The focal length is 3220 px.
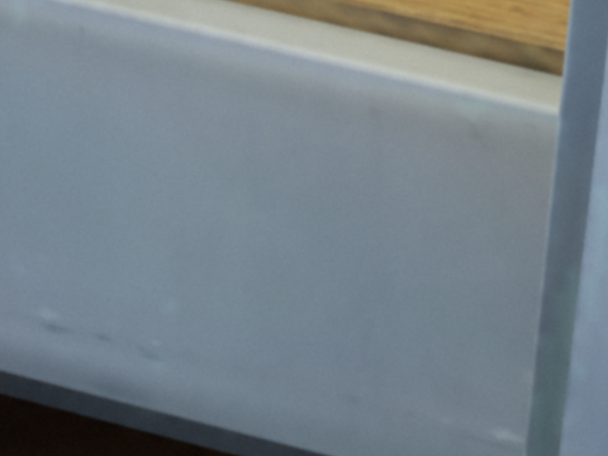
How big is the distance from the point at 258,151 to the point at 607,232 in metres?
0.18

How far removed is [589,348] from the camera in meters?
0.76

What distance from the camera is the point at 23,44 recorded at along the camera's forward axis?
0.91m

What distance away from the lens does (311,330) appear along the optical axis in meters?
0.94

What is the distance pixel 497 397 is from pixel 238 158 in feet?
0.34

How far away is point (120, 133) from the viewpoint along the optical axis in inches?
36.06

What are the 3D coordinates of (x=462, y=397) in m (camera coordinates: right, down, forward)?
(0.046, 0.049, 0.932)

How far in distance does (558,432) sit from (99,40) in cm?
19.2

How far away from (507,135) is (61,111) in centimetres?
13.3

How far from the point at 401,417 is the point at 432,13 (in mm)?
130

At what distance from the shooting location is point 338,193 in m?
0.90

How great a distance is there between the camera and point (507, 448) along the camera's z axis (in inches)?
36.90

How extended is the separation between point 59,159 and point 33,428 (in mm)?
937

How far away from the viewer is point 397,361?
0.93m

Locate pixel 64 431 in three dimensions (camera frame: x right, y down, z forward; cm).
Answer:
(-13.8, 11.7, 185.2)

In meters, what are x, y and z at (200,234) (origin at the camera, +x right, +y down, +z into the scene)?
(-0.030, 0.002, 0.928)

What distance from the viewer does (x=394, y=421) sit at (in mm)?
946

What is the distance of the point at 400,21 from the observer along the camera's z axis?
2.897 feet
